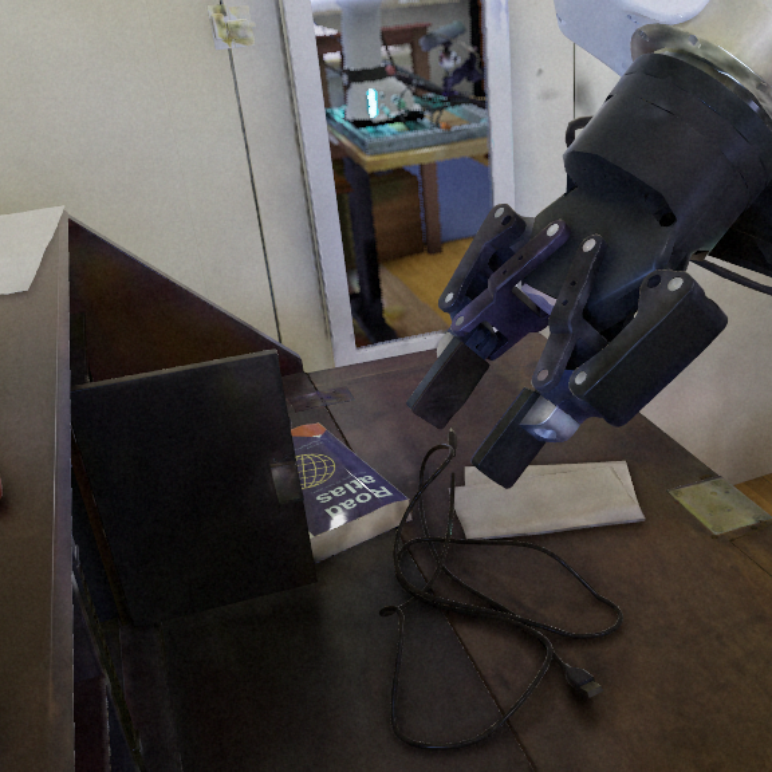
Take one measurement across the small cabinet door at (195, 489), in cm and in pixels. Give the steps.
Real size ~ 15.1 cm
Opposite edges: (97, 508), (297, 471)
Apparent size = sqrt((297 - 97)**2 + (508 - 471)**2) = 203 px
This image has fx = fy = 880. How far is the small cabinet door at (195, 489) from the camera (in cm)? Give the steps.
Distance = focal length * real size / apparent size = 880 * 15.1 / 203 = 65.5 cm
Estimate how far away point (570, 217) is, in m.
0.378
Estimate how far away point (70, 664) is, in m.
0.355
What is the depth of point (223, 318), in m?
1.078
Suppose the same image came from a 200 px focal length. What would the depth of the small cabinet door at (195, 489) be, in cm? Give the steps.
Distance = focal length * real size / apparent size = 200 * 15.1 / 203 = 14.9 cm
